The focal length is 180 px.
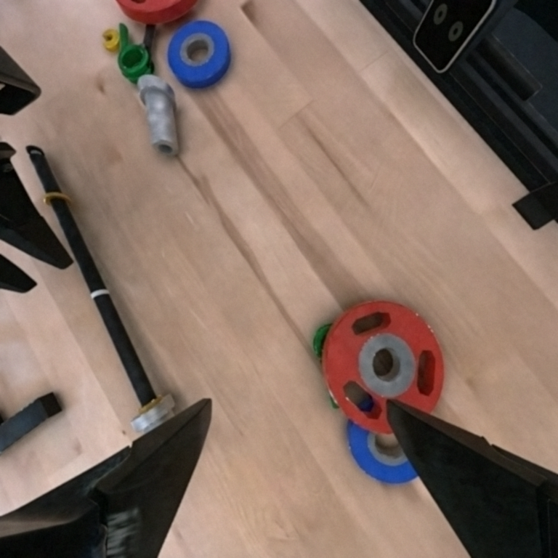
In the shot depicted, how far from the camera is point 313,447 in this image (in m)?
0.159

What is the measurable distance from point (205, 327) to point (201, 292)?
0.033m

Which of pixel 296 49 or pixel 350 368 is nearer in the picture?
pixel 350 368

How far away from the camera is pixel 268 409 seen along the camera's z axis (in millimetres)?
164

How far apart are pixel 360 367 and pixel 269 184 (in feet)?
0.577

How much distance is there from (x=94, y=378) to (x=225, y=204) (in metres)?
0.216

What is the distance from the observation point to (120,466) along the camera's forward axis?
0.045 meters

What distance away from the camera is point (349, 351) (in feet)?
0.452

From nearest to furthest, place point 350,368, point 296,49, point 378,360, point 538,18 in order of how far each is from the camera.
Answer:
point 350,368 → point 378,360 → point 296,49 → point 538,18

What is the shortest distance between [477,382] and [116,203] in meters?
0.371

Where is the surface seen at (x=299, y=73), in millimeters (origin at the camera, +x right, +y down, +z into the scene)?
(20, -201, 178)

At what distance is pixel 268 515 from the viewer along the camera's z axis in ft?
0.522

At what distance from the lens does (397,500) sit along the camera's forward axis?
15.1 centimetres

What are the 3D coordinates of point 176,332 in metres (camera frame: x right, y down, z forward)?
(-0.099, 0.051, 0.176)

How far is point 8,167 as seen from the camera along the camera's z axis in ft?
0.367

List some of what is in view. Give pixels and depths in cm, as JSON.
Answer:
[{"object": "red plate", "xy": [356, 360], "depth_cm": 13.7}, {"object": "clip", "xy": [112, 36], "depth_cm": 19.6}, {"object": "bar", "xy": [153, 416], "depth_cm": 14.5}, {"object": "blue plate", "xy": [181, 48], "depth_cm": 18.1}, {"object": "sleeve", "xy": [166, 139], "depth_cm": 16.5}, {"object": "collar", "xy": [139, 54], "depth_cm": 18.8}]

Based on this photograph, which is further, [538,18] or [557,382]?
[538,18]

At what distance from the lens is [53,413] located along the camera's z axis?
0.173 metres
